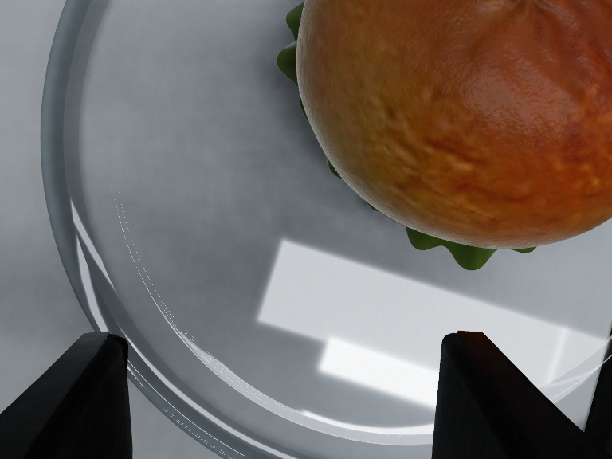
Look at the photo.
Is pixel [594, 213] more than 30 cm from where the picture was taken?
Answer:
No.
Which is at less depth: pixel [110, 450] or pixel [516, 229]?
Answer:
pixel [110, 450]
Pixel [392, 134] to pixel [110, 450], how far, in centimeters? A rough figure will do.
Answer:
11
